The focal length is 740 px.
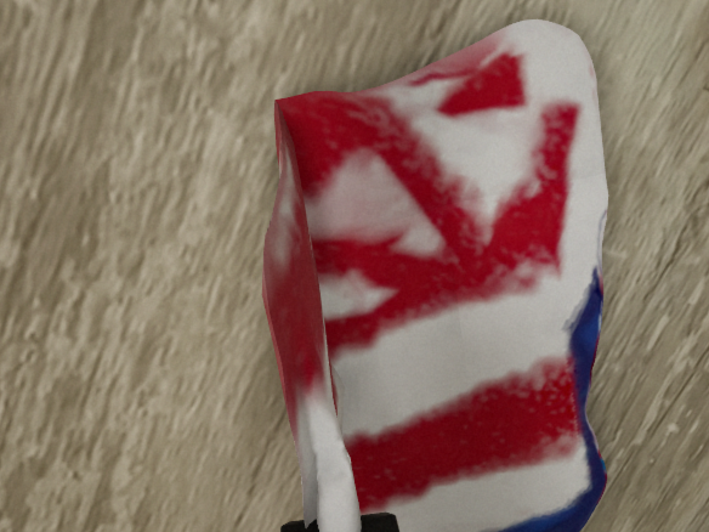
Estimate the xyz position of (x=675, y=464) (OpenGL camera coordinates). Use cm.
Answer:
(14.5, -8.9, -33.1)

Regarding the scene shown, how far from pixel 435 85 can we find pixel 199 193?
0.301 ft

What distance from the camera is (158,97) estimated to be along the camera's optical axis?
10.02 inches

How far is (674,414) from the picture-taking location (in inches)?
12.64

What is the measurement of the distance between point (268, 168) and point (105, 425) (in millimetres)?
124

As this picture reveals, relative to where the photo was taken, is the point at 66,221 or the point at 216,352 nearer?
the point at 66,221

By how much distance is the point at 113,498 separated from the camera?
1.016 feet

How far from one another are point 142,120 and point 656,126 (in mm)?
186

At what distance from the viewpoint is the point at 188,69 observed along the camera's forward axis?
0.827 ft

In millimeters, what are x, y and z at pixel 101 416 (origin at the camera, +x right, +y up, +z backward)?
(-101, -60, -296)

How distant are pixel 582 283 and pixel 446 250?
2.21 inches

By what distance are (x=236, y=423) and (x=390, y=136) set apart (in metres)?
0.134

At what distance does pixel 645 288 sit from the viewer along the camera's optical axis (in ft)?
0.977

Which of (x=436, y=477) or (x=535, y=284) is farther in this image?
(x=436, y=477)

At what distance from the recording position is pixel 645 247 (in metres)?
0.291

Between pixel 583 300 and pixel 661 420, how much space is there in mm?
80

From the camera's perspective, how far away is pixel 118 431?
29.9 cm

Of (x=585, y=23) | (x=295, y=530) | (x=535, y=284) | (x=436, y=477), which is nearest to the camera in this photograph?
(x=295, y=530)

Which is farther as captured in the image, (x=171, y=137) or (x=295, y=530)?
(x=171, y=137)

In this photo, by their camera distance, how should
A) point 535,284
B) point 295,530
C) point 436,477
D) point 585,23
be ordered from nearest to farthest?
point 295,530
point 585,23
point 535,284
point 436,477

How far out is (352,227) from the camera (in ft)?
0.843

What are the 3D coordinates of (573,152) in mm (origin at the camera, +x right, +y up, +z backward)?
(79, 41, -265)

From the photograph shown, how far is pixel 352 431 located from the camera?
0.963ft
